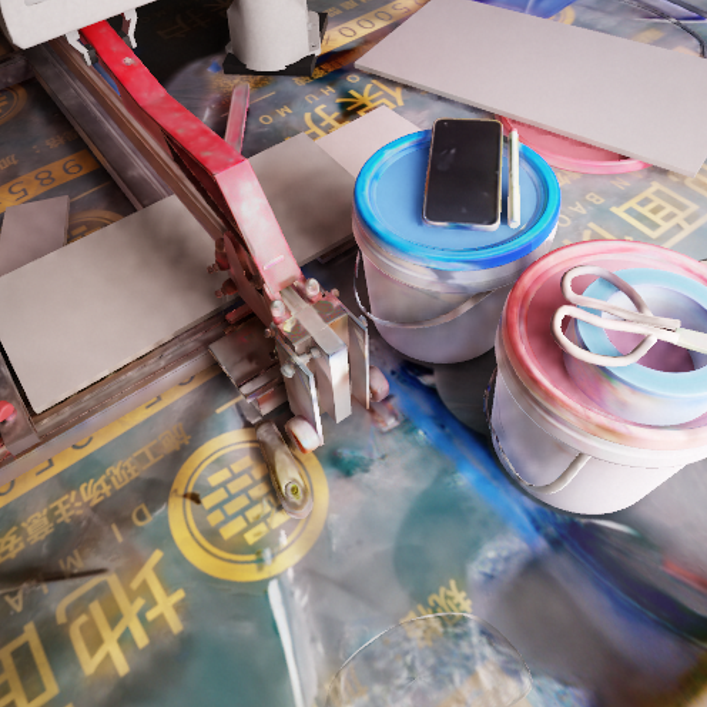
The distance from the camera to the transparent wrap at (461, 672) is 21.6 inches.
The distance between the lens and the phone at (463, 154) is 25.9 inches.
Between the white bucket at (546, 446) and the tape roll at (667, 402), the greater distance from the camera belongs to the white bucket.
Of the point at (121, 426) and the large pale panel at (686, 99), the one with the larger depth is the large pale panel at (686, 99).
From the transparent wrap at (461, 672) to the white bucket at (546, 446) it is 8.3 inches.
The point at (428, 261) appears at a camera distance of 23.1 inches.
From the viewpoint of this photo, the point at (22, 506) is 26.1 inches away.
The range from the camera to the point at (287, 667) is 22.1 inches.
